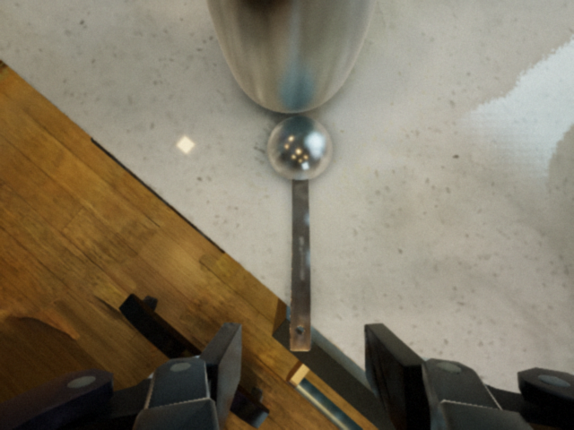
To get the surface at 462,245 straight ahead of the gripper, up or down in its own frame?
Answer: In the gripper's frame, pointing straight at the surface at 462,245 requires the gripper to move up.
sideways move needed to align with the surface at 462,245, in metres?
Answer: 0.108 m right to line up with the surface at 462,245.
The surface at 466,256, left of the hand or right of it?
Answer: Right!
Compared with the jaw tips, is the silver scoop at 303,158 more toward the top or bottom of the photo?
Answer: The silver scoop at 303,158 is nearer the top of the photo than the jaw tips.
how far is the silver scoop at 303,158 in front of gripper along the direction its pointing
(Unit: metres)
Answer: Roughly 0.048 m ahead of the tips.
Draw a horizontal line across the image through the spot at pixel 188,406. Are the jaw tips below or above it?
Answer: The jaw tips appear above the spot at pixel 188,406 in the image.
